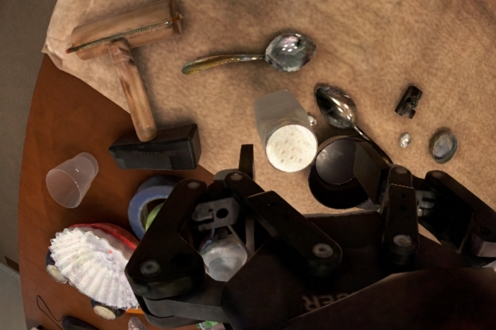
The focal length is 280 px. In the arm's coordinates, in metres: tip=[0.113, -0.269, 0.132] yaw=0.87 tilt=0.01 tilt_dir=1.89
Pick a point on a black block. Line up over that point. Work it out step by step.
Black block: pixel (129, 156)
Going straight down, the gripper lands at: (295, 136)
Gap right in the image: about -0.163 m
Gap up in the image: about -0.044 m
Image right, in the arm's axes = (cos(yaw), sin(yaw)) = (cos(0.87), sin(0.87)) = (0.645, 0.764)
Image up, in the arm's axes = (-sin(yaw), cos(yaw)) = (-0.764, 0.645)
Move = gap right * image right + gap up * image up = -0.163 * (0.645, 0.764) + (-0.044) * (-0.764, 0.645) = (-0.072, -0.153) m
Goal = tip + move = (0.113, -0.269) + (-0.072, -0.153) = (0.041, -0.422) m
Distance to move = sqrt((-0.072)^2 + (-0.153)^2) = 0.169 m
Lined up already (within 0.02 m)? 0.169 >= 0.02, so no
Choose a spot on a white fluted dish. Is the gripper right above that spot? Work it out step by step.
White fluted dish: pixel (87, 261)
Going straight down, the gripper lands at: (295, 136)
Gap right in the image: about -0.286 m
Gap up in the image: about -0.226 m
Image right, in the arm's axes = (cos(yaw), sin(yaw)) = (cos(0.87), sin(0.87)) = (0.645, 0.764)
Image up, in the arm's axes = (-sin(yaw), cos(yaw)) = (-0.764, 0.645)
Move = gap right * image right + gap up * image up = -0.286 * (0.645, 0.764) + (-0.226) * (-0.764, 0.645) = (-0.012, -0.364) m
Goal = tip + move = (0.113, -0.269) + (-0.012, -0.364) = (0.101, -0.633) m
Distance to move = sqrt((-0.012)^2 + (-0.364)^2) = 0.364 m
Lined up (within 0.02 m)? 0.364 >= 0.02, so no
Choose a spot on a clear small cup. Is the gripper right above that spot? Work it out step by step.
Clear small cup: pixel (69, 194)
Going straight down, the gripper lands at: (295, 136)
Gap right in the image: about -0.256 m
Gap up in the image: about -0.093 m
Image right, in the arm's axes = (cos(yaw), sin(yaw)) = (cos(0.87), sin(0.87)) = (0.645, 0.764)
Image up, in the arm's axes = (-sin(yaw), cos(yaw)) = (-0.764, 0.645)
Move = gap right * image right + gap up * image up = -0.256 * (0.645, 0.764) + (-0.093) * (-0.764, 0.645) = (-0.094, -0.256) m
Goal = tip + move = (0.113, -0.269) + (-0.094, -0.256) = (0.019, -0.525) m
Distance to move = sqrt((-0.094)^2 + (-0.256)^2) = 0.273 m
Lined up (within 0.02 m)? 0.273 >= 0.02, so no
